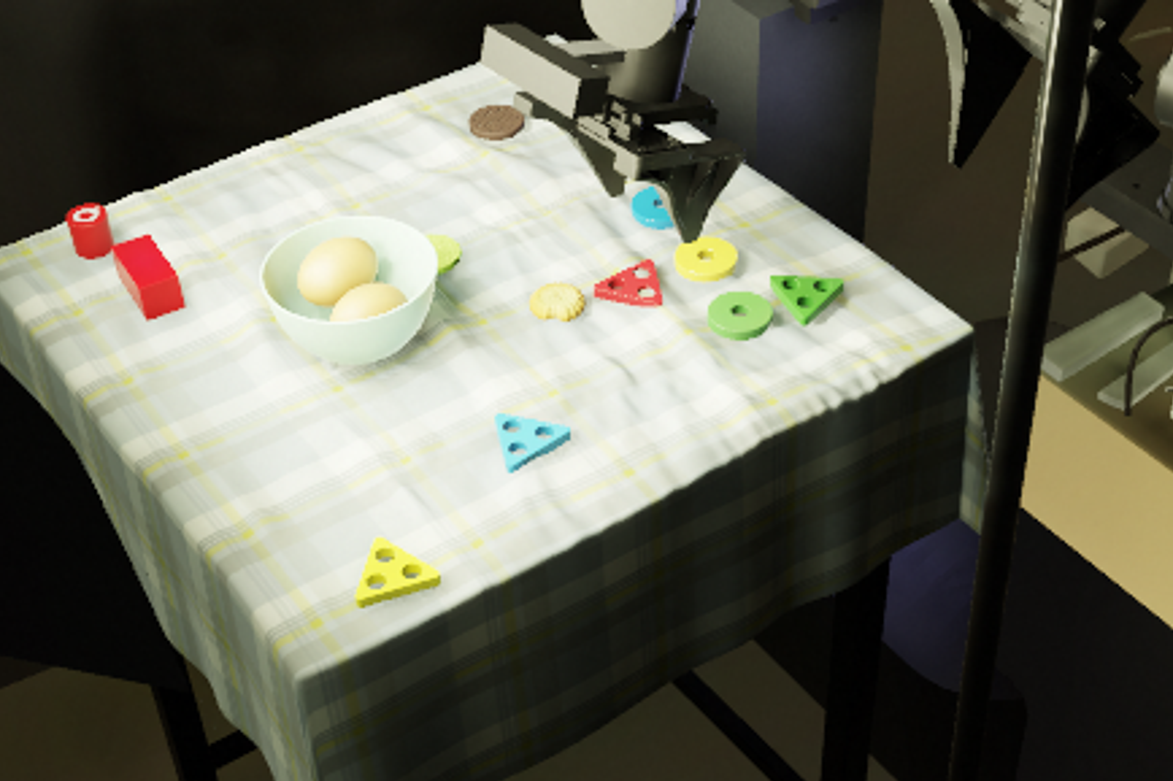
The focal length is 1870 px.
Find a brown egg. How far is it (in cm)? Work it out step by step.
Pixel: (331, 274)
Edges: (300, 292), (372, 246)
Apparent size = √((372 - 300)² + (292 - 246)²) = 85 px
Actual size ≈ 5.8 cm
Depth = focal length · actual size / apparent size = 1870 · 5.8 / 85 = 127.6 cm
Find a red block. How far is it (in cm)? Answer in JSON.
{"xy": [147, 276], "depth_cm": 129.4}
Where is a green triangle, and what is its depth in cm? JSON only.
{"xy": [801, 287], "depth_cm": 130.2}
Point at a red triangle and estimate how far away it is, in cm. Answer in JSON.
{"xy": [620, 295], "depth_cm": 130.1}
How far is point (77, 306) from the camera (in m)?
1.32
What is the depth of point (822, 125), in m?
1.71
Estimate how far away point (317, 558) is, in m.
1.14
